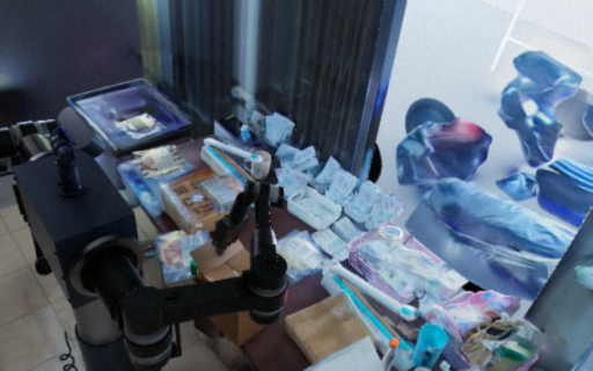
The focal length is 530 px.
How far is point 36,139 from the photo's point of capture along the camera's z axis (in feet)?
4.774

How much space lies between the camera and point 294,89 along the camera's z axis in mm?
2499

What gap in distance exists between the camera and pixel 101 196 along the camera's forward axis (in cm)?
123.3

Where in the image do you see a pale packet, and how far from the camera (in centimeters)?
(360, 205), 219.3 centimeters

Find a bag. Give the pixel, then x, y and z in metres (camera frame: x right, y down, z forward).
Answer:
(507, 337), at (0.639, 0.461, 1.602)

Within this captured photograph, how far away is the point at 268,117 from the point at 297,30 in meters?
0.427

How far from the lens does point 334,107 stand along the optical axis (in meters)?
2.299

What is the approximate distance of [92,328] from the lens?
1476 mm

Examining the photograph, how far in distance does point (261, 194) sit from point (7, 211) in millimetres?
2322

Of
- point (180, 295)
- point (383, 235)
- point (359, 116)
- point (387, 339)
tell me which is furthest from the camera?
point (359, 116)

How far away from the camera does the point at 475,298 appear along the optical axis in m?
1.764

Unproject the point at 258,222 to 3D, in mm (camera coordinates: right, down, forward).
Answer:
(-94, 91, 1320)

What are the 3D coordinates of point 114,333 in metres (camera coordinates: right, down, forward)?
(-0.525, 0.425, 1.524)

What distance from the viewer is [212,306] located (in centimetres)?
104.5

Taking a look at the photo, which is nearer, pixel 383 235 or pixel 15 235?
pixel 383 235

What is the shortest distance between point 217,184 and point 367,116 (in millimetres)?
660

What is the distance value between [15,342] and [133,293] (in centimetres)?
178.7

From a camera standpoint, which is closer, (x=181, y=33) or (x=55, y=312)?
(x=55, y=312)

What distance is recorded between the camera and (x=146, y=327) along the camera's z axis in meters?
1.000
